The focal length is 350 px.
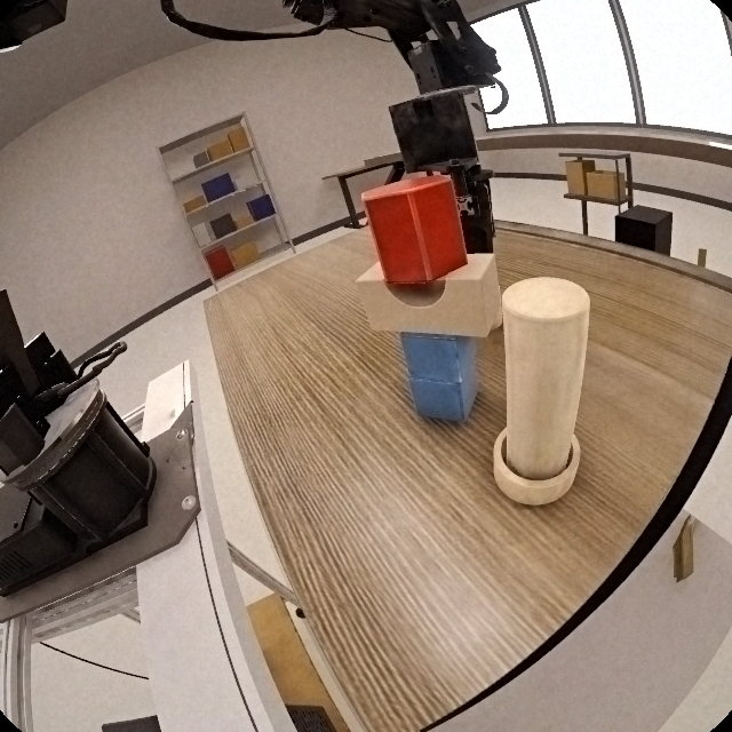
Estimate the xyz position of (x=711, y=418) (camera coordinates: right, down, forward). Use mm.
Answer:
(273, 41, 173)

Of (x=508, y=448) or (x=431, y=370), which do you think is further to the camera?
(x=431, y=370)

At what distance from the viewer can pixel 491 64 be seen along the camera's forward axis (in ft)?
0.468

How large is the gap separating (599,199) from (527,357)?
68.31 inches

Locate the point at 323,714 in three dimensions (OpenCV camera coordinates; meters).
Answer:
(-0.074, 0.603, 0.379)

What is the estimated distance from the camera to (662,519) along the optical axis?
191 mm

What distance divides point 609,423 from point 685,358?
0.298 feet

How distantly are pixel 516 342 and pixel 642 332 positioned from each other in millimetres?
179

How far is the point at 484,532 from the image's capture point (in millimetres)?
131

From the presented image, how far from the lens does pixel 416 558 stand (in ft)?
0.427

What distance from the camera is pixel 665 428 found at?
133 mm

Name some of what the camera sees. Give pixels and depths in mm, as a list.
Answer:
- wooden ring (530,488): 126 mm
- blue cube (423,360): 171 mm
- red faceted block (414,233): 128 mm
- tall wooden cylinder (535,376): 102 mm
- wooden arch block (451,312): 147 mm

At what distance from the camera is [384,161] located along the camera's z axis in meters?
0.547

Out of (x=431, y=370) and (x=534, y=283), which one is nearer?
(x=534, y=283)

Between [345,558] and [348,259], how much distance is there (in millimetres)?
435

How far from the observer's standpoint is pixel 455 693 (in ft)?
0.259

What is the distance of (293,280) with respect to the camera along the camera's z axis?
1.598 feet
